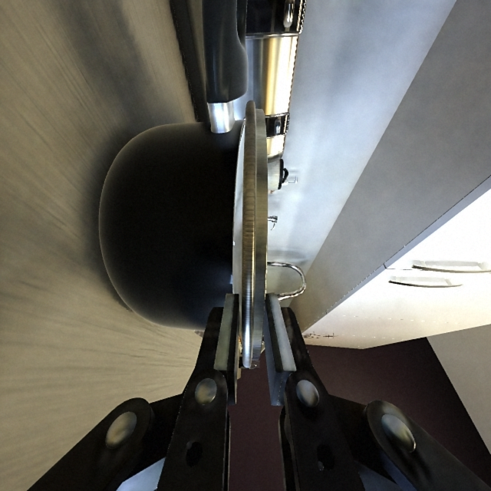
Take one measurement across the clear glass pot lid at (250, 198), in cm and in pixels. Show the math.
Actual span ≈ 15.5 cm
Endpoints: (250, 100), (250, 366)
Span in the image = 366 - 100 = 266 px
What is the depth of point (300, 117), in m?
0.480
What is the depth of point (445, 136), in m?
0.327
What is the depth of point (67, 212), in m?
0.102
